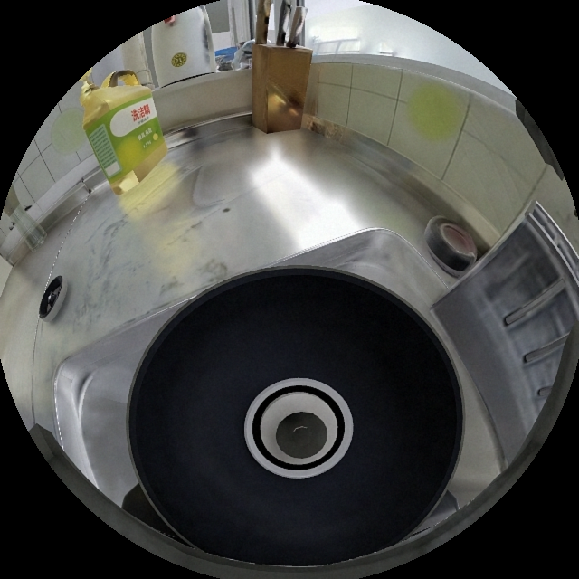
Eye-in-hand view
Prompt: How far does the camera sit from the wooden knife block at <270, 69>?
A) 0.447 meters
B) 0.300 meters
C) 0.201 meters
Response: C) 0.201 meters

Prompt: Distance of the white thermos jug at <207, 71> from the lens?
A) 0.243 meters
B) 0.133 meters
Response: A) 0.243 meters

Prompt: What distance separates pixel <96, 373> from the camera?
A) 0.126 meters
B) 0.270 meters
Response: A) 0.126 meters

Prompt: Is the small round disc at <449, 242> in front of the yellow dish soap bottle at <137, 135>, as seen from the camera?
A) No
B) Yes
Response: B) Yes

Prompt: Does the camera see pixel <94, 383> from a shorter distance than pixel <282, 488>?
A) No
B) Yes
Response: A) No

Prompt: Camera-to-pixel <269, 79> range?
A) 0.057 meters
B) 0.221 meters
C) 0.113 meters
D) 0.029 meters
Response: B) 0.221 meters

Prompt: Which sits in front relative to the camera, pixel <500, 374> or pixel <132, 323>?
A) pixel <500, 374>
B) pixel <132, 323>
Response: A) pixel <500, 374>

